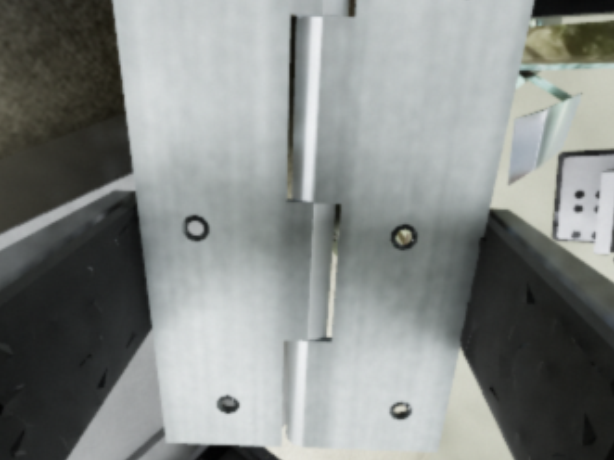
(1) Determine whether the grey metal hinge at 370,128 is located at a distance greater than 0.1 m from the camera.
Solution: nope
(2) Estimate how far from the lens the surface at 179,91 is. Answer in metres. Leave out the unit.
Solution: 0.065
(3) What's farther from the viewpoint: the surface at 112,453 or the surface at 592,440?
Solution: surface at 112,453
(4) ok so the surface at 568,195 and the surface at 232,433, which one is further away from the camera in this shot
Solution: surface at 568,195
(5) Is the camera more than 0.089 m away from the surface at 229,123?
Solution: nope
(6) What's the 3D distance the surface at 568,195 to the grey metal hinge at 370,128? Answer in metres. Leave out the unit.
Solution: 0.175
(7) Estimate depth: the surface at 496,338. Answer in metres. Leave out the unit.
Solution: 0.062
